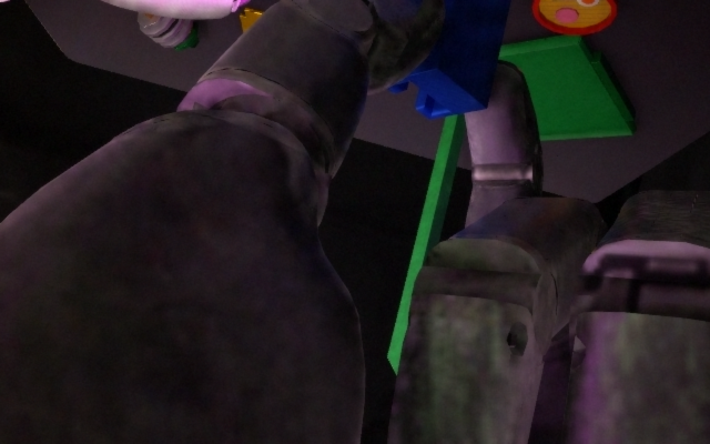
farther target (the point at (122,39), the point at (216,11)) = point at (122,39)
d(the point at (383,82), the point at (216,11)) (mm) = 181
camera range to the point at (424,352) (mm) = 70
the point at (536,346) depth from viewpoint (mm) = 70
